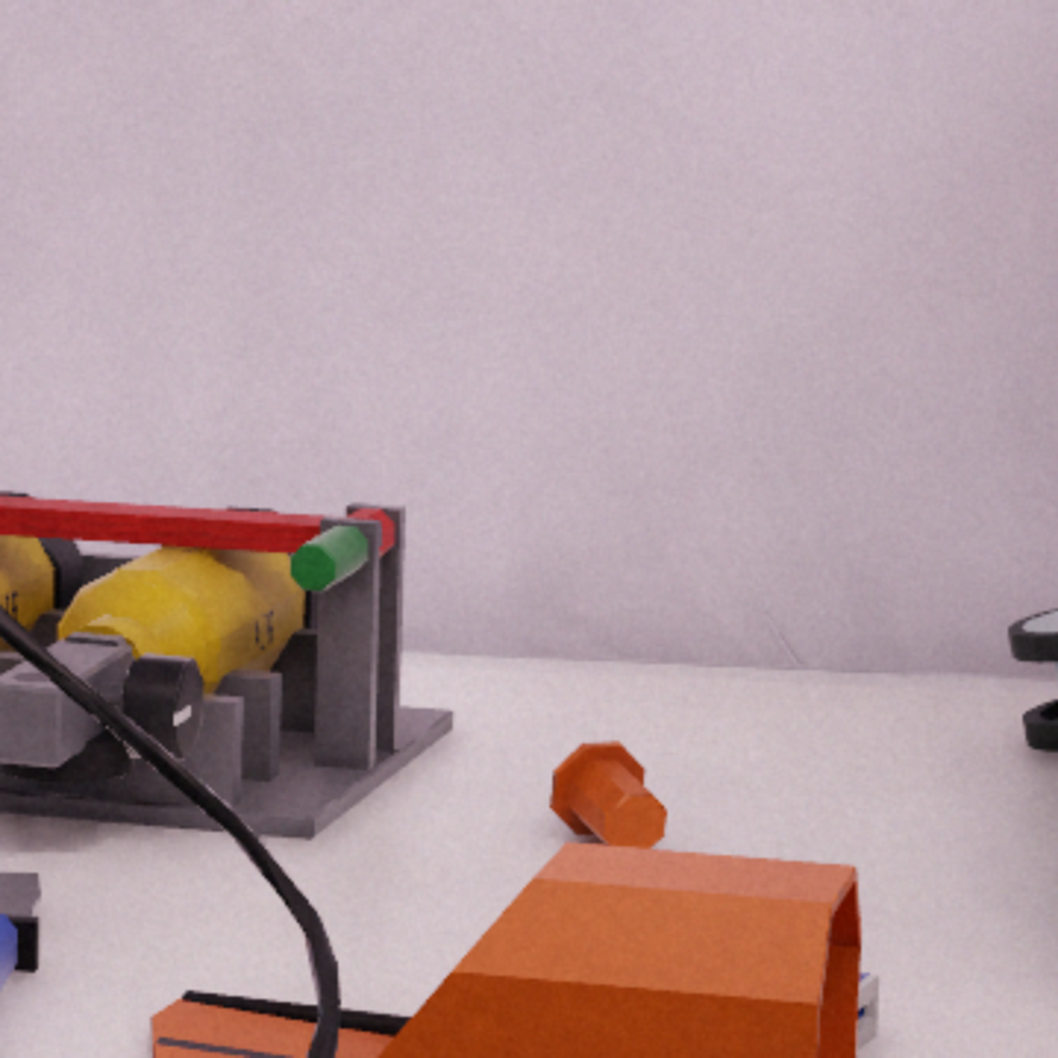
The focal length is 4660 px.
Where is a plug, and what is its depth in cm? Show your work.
Location: (624, 812)
Opposite edges: (577, 834), (643, 768)
Apparent size = sqrt((643 - 577)^2 + (834 - 768)^2) = 93 px
Physical size: about 3.1 cm
Distance from the camera = focal length * physical size / apparent size = 4660 * 3.1 / 93 = 155.3 cm
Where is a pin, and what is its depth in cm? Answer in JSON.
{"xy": [312, 568], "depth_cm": 157.1}
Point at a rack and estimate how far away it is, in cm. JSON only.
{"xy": [263, 742], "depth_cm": 159.9}
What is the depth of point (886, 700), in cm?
181.7
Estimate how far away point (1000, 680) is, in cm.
186.7
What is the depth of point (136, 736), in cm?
109.1
